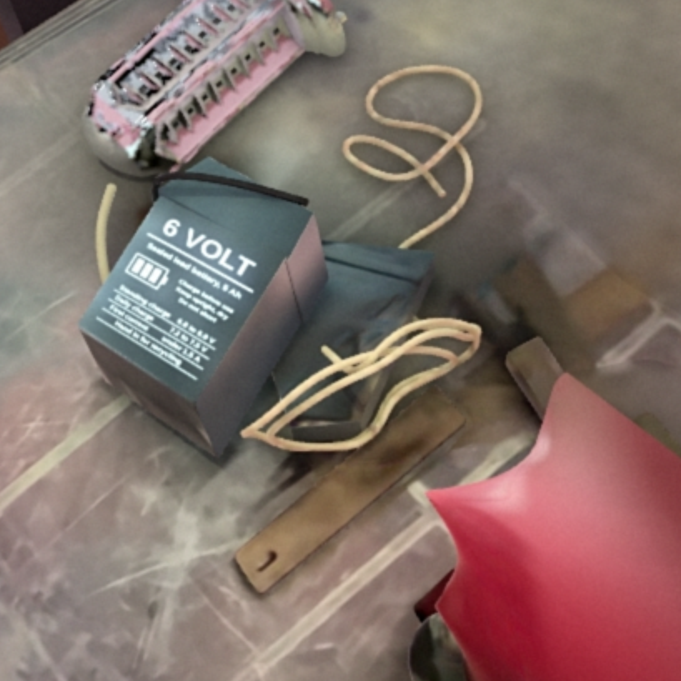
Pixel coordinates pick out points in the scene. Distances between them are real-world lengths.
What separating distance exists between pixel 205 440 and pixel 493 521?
16.9cm

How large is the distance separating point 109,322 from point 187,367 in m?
0.05

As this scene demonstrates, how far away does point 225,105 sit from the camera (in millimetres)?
742

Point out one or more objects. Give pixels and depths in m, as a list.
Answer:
- red curved sheet (525,630): 0.528 m
- mottled ribbed cylinder (125,129): 0.711 m
- cream cord (335,447): 0.654 m
- brown flat bar (353,480): 0.656 m
- battery (183,315): 0.627 m

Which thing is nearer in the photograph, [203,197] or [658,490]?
[658,490]

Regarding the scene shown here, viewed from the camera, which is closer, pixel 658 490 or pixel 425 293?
pixel 658 490

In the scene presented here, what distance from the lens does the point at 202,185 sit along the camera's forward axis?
645 mm

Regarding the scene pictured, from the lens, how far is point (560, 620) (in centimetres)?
52.4

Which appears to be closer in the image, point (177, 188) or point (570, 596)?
point (570, 596)

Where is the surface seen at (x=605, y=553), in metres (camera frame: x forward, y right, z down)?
(0.527, 0.098, 0.079)

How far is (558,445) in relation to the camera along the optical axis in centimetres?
54.7

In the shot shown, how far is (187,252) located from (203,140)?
4.83 inches

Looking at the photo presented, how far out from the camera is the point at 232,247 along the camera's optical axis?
0.63m

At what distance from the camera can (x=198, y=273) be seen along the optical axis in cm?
63.1

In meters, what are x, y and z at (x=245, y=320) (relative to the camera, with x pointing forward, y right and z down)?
(0.618, -0.041, -0.009)

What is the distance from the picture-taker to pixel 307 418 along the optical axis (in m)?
0.65

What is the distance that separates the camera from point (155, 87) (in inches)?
28.38

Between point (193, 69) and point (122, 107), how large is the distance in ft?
0.13
